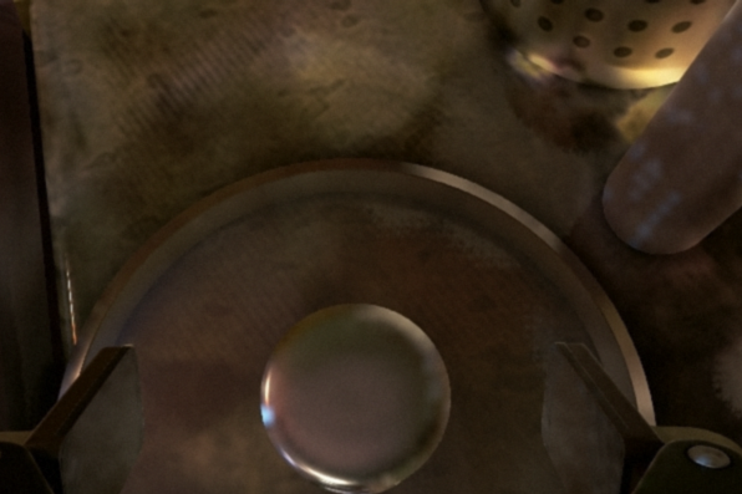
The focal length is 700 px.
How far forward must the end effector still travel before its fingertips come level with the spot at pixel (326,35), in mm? 160 millimetres
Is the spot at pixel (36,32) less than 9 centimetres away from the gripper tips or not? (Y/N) N
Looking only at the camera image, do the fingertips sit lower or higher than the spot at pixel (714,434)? Higher
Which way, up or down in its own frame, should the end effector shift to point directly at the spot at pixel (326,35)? Up
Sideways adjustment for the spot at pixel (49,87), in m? Left 0.113 metres
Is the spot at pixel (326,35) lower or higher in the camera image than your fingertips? Higher
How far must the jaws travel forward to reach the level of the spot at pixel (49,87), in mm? 146 millimetres
